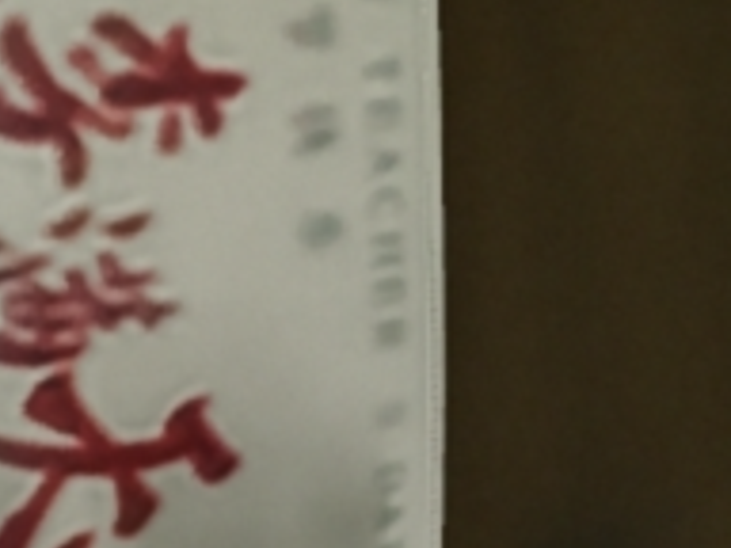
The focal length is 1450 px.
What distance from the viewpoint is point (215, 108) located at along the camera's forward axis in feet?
0.48

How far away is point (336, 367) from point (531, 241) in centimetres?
2.9

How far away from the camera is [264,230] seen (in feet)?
0.51

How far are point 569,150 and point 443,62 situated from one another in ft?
0.07

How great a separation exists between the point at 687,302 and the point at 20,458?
0.09 meters

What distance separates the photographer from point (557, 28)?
169 mm

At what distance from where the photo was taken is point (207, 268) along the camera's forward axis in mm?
152

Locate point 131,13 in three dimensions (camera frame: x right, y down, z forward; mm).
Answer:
(-23, -26, 141)

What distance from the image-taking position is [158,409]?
0.15 metres

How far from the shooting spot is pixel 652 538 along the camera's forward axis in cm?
19.5

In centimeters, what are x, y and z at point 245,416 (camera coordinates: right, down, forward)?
(-1.3, 1.6, 15.9)

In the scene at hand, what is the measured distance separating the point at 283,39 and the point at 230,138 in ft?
0.04

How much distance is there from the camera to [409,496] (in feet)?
0.57

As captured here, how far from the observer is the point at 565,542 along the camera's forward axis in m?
0.19

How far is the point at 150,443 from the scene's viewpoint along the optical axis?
0.507 feet

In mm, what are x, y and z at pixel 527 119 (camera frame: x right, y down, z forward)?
(18, -18, 170)

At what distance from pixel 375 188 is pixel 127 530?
1.82 inches
